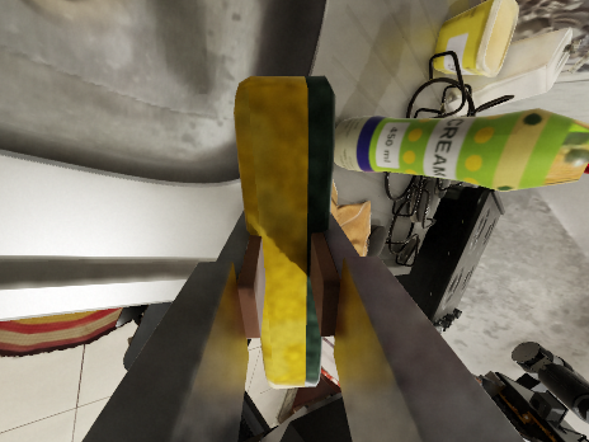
Q1. Measure the sideways offset of the pan support at pixel (463, 89) from the jaws. (Unit: cm) Round it.
A1. right: 28 centimetres

Q2. What offset, measured in the gripper's frame, separates the fingertips from the green cleaner bottle at pixel (554, 137), in cm? Round it.
A2. right: 20 centimetres, then up: 2 centimetres, then forward: 10 centimetres

Q3. How far should the end effector advance along its axis to be level with the pan support at pixel (463, 89), in cm? Round it.
A3. 34 centimetres

Q4. Q: Based on the wrist camera image, which vertical direction must the end effector shift to point directly at the pan support at pixel (463, 89)?
A4. up

